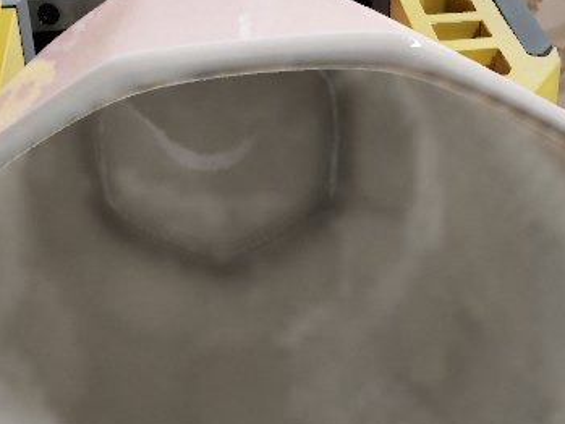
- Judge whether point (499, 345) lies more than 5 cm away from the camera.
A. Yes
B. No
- A
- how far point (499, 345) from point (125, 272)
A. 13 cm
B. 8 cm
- B
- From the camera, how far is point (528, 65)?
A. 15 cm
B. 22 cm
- A
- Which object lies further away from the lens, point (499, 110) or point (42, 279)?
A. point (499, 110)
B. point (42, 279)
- B
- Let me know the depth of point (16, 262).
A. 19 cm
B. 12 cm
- B
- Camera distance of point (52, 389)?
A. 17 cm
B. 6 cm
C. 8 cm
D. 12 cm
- D
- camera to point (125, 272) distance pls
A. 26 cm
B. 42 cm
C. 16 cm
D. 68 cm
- C
